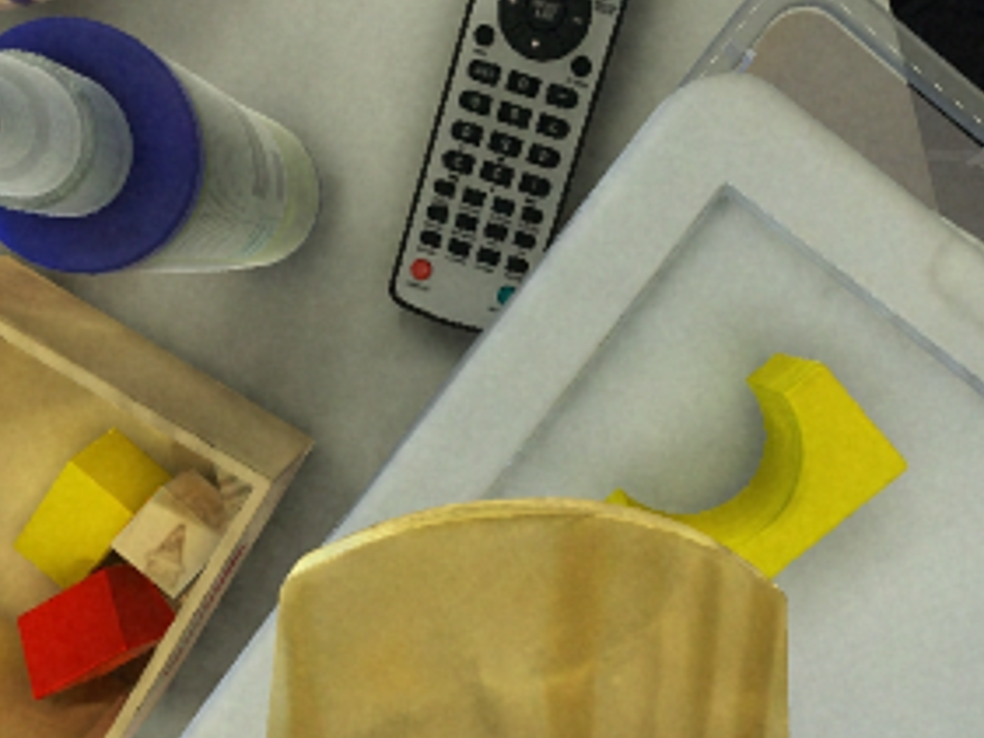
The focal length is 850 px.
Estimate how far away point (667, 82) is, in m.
0.297
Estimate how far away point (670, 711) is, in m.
0.101
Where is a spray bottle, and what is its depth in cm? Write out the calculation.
Position in the image: (141, 134)
Edges: (129, 272), (166, 56)
Apparent size = sqrt((166 - 129)**2 + (272 - 56)**2) = 219 px
Actual size ~ 4.4 cm
Distance = focal length * actual size / apparent size = 850 * 4.4 / 219 = 17.1 cm
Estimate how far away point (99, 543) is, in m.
0.312
